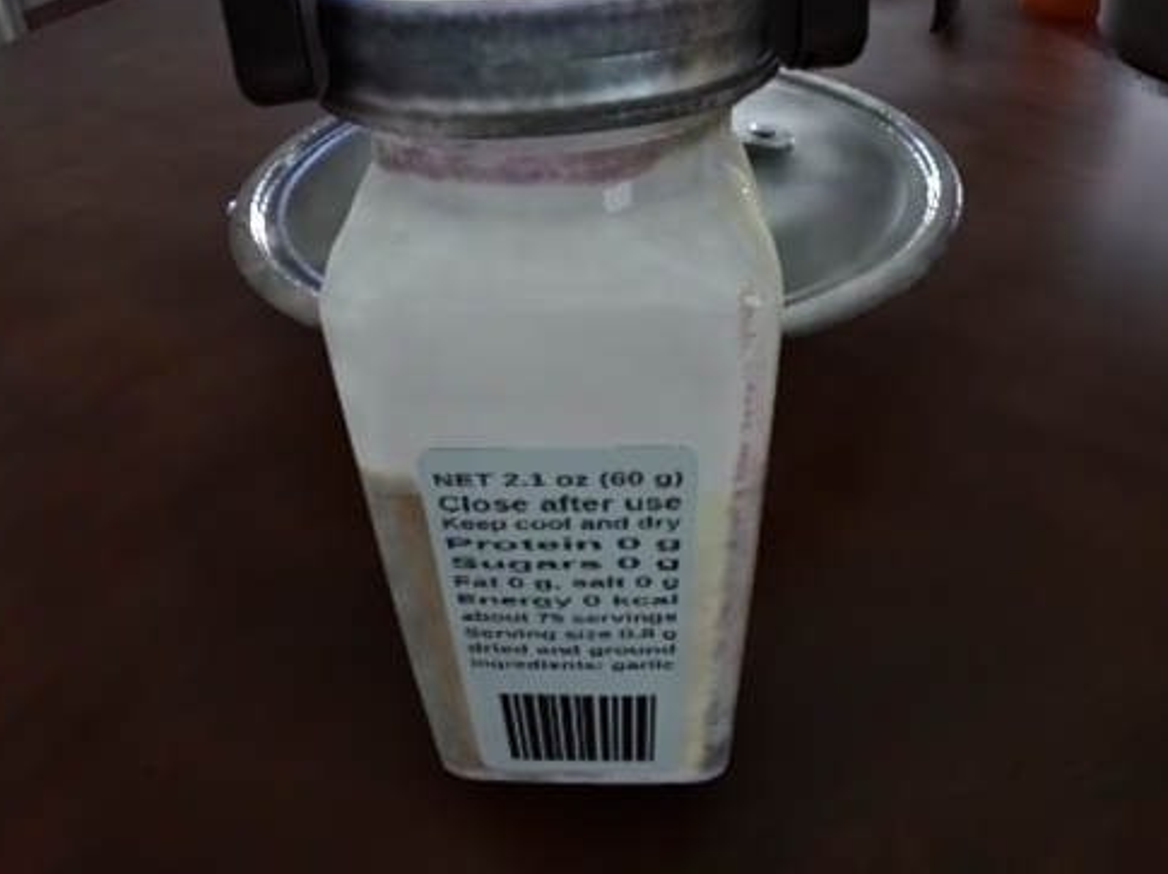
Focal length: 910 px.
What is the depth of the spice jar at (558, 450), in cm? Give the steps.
Physical size ≈ 4.0 cm
Endpoints: (359, 466), (770, 435)
Size in the image = sqrt((770 - 359)^2 + (466 - 435)^2) = 412 px
Depth = focal length * physical size / size in the image = 910 * 4.0 / 412 = 8.8 cm
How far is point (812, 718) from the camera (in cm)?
14.0
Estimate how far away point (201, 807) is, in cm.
12.8
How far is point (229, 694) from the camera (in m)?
0.15
